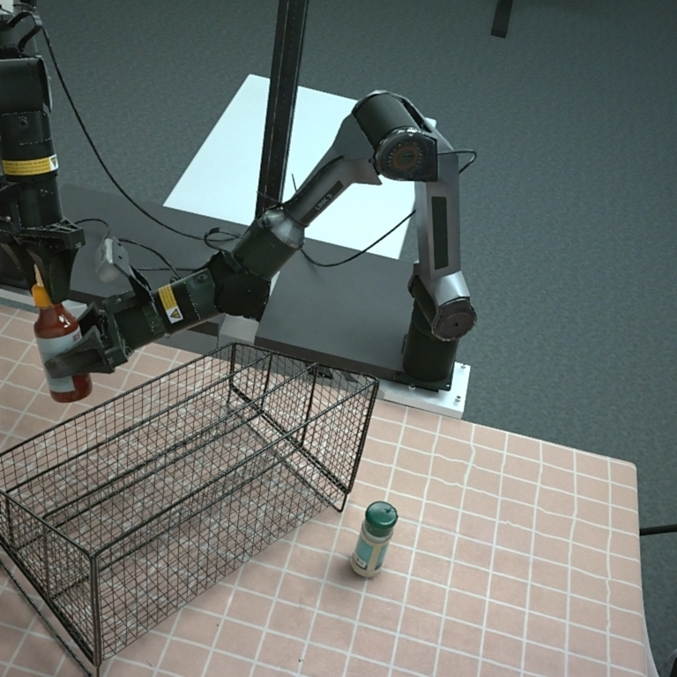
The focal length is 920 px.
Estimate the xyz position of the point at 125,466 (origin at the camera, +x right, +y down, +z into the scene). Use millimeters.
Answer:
(-251, 151, 1082)

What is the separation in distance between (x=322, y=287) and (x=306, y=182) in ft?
1.221

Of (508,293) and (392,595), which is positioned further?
(508,293)

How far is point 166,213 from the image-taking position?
1462 mm

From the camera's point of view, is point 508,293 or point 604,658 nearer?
point 604,658

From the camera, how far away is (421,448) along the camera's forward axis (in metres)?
1.231

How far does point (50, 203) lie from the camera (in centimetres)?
98.4

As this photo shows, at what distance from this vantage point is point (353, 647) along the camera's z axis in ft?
3.291

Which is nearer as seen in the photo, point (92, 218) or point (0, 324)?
point (0, 324)

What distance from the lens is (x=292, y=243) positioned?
1.034 m

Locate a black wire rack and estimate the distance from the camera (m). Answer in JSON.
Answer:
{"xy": [78, 640], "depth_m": 0.913}

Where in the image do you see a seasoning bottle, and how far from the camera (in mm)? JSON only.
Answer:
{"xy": [372, 554], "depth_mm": 1039}

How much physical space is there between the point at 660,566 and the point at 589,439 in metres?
0.380

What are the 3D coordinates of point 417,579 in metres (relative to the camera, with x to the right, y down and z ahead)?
(0.093, 0.284, 1.079)

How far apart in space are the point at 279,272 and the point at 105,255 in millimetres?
391

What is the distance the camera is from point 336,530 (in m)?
1.111

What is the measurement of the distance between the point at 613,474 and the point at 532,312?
1.484 m

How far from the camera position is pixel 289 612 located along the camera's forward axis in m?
1.023

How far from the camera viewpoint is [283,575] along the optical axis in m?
1.055
